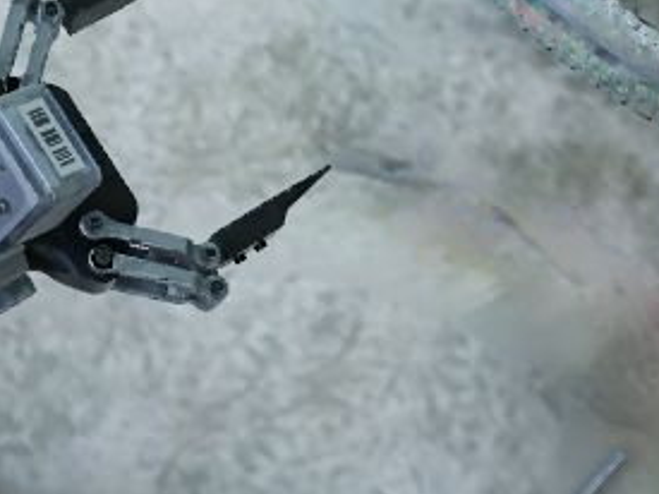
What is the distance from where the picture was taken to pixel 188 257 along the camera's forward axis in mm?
525

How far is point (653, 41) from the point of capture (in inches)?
29.54

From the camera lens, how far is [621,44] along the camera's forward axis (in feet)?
2.825

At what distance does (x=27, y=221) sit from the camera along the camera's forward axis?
0.462 metres

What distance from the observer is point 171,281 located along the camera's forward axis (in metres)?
0.514

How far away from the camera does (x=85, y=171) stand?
0.459 meters

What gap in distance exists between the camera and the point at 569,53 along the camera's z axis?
0.899 meters

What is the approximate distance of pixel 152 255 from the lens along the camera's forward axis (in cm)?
54.0

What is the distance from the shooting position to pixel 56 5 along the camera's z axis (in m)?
0.531
